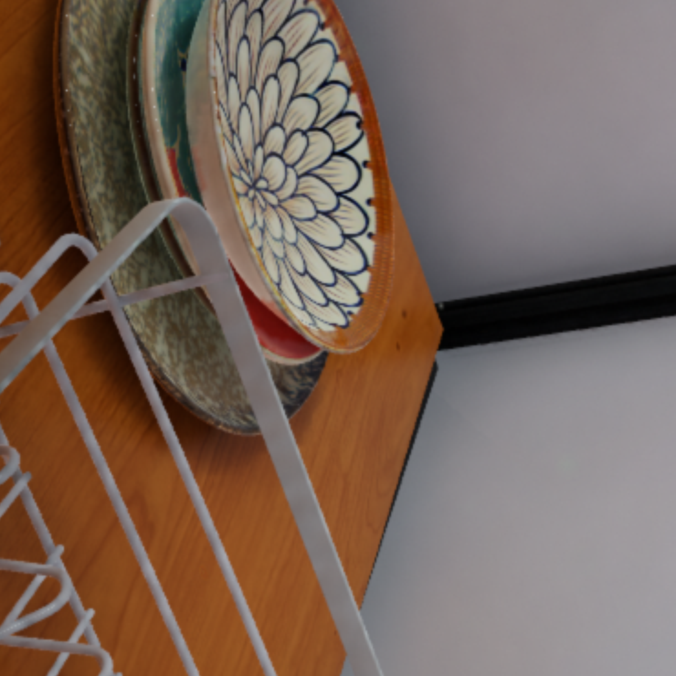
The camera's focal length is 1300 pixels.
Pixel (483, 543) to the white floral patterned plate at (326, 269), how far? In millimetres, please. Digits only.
250
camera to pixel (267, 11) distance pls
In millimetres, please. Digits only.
652
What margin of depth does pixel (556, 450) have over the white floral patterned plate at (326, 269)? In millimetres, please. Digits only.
215
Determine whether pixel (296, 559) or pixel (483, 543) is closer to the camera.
pixel (296, 559)
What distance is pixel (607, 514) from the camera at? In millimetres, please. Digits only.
818
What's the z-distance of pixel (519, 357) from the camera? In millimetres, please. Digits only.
1008
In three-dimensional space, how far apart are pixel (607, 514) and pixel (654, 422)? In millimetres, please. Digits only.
94
